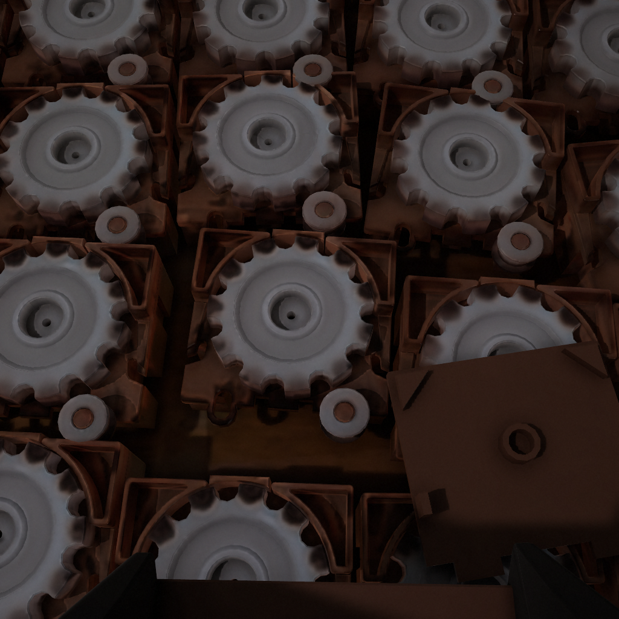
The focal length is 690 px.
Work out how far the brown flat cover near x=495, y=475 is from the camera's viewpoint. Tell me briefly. Along the camera's viewing axis, the brown flat cover near x=495, y=475 is 6.7 in out.
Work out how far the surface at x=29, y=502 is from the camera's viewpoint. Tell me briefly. Along the camera's viewing axis, the surface at x=29, y=502 is 6.8 in out.
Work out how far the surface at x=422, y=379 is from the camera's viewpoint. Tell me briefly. Along the camera's viewing axis, the surface at x=422, y=379 is 7.1 in out.
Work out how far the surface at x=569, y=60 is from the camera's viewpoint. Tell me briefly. Along the camera's viewing axis, the surface at x=569, y=60 is 8.9 in out.
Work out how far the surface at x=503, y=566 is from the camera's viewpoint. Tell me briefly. Along the camera's viewing axis, the surface at x=503, y=566 is 6.5 in out.
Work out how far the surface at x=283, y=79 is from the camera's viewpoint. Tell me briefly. Along the camera's viewing axis, the surface at x=283, y=79 is 8.9 in out.
